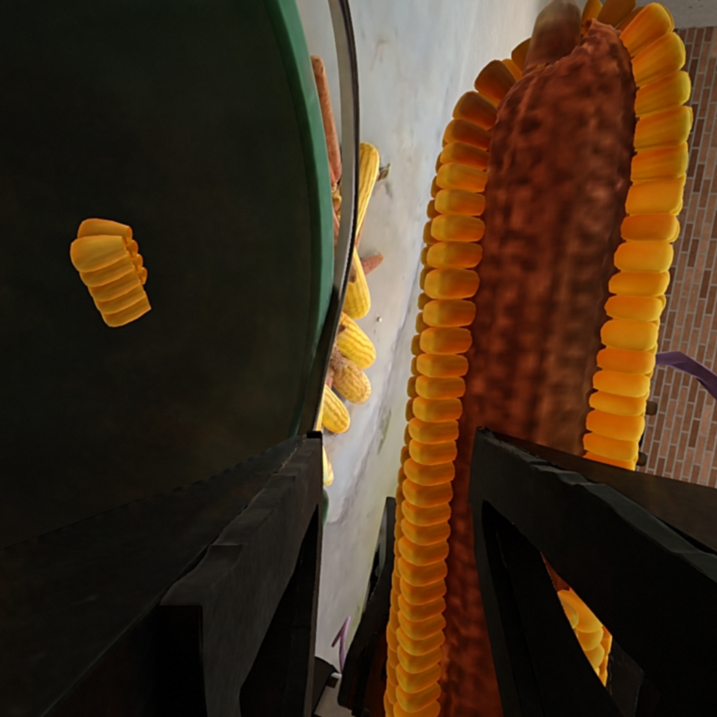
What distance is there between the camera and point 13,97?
0.248m

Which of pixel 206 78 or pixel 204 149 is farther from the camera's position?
pixel 204 149

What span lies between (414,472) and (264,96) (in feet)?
0.565

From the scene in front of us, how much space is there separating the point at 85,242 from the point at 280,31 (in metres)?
0.134

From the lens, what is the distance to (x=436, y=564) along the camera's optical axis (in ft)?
0.362

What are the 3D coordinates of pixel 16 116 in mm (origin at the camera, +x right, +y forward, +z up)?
(-163, 255, 115)

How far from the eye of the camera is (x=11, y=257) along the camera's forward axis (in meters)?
0.299

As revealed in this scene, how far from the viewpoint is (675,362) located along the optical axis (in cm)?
23.5

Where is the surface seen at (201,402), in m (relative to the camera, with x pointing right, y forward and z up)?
(-0.078, 0.264, -0.022)

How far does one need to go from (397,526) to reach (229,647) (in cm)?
8.7

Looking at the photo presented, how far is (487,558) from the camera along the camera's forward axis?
0.270 ft

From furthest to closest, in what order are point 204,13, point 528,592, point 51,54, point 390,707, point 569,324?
point 51,54, point 204,13, point 390,707, point 569,324, point 528,592

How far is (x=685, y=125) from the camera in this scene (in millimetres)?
92

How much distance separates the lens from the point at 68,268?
288mm

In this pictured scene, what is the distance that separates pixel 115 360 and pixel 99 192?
8.5 centimetres

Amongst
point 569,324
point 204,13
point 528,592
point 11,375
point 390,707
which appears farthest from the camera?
point 11,375

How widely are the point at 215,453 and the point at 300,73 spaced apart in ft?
0.557

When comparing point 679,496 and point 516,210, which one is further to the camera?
point 516,210

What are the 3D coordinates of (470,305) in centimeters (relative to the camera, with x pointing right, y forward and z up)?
(2.2, 10.5, 1.0)

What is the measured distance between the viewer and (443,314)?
10.2cm

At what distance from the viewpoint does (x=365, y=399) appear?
0.892 m

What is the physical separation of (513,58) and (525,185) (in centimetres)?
3.6

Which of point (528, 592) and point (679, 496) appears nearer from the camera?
point (679, 496)
